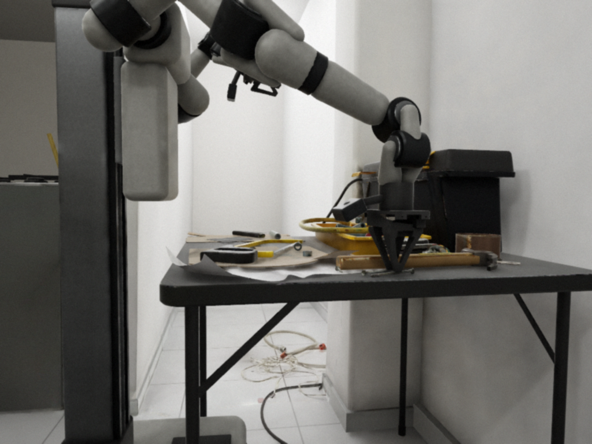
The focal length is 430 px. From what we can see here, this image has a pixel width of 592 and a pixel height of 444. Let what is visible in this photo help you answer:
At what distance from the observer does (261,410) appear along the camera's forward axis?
1641mm

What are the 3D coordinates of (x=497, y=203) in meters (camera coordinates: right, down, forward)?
(0.477, -0.044, 1.020)

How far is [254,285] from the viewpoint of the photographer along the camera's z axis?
25.54 inches

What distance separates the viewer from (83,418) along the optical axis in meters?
0.94

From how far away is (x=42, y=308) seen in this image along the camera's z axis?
1.62 m

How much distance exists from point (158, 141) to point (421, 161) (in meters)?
0.53

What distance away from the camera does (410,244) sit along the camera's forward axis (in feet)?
2.31

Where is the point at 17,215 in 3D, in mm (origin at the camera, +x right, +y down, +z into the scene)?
(-1029, -25, 1590)

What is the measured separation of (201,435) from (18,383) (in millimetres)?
942

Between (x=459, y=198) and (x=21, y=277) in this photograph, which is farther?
(x=21, y=277)

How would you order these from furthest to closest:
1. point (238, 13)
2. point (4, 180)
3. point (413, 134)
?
point (4, 180), point (413, 134), point (238, 13)

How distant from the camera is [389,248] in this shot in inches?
27.31

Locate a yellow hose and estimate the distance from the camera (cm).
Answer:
(319, 230), 108.7 cm

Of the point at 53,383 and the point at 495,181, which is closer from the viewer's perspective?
the point at 495,181

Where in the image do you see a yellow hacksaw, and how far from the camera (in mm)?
(241, 252), 807 mm

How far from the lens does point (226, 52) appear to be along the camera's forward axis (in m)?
0.67

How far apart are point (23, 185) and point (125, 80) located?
3.274 ft

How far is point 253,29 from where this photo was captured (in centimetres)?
62.7

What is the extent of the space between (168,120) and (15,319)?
119.8cm
